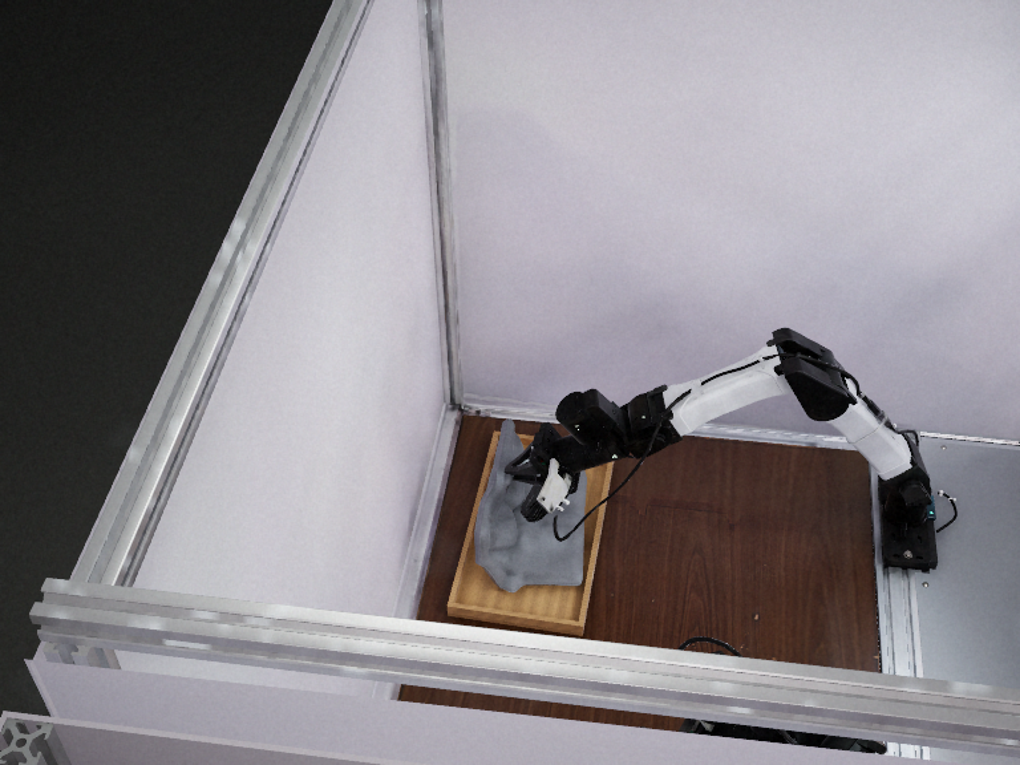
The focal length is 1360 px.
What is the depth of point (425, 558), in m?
2.19
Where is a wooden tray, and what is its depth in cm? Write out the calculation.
Position in the image: (502, 615)
Edge pixels: (451, 607), (582, 627)
Size in pixels = sqrt((582 - 451)**2 + (627 - 607)**2) = 133 px
Actual size ~ 20.2 cm
Distance from the camera = focal length * actual size / size in pixels = 1360 * 20.2 / 133 = 206.6 cm
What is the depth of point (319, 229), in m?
1.47
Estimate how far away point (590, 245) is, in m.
2.17
